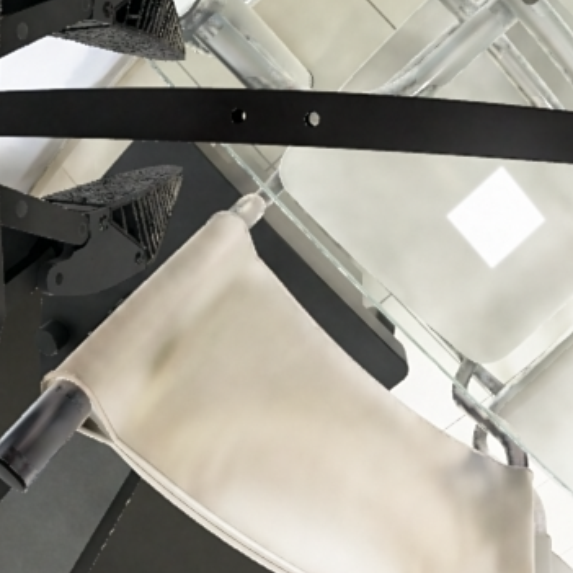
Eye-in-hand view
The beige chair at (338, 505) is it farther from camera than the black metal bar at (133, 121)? yes
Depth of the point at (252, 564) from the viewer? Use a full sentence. Along the camera's viewing axis, the point at (252, 564) is 55.9 in out.
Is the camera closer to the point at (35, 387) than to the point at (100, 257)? no
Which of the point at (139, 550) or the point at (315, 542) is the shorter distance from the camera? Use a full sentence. Between the point at (315, 542) and the point at (139, 550), the nearer to the camera turns out to be the point at (315, 542).
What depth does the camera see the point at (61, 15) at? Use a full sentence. Relative to the camera, the point at (61, 15) sits at a depth of 3.8 in.
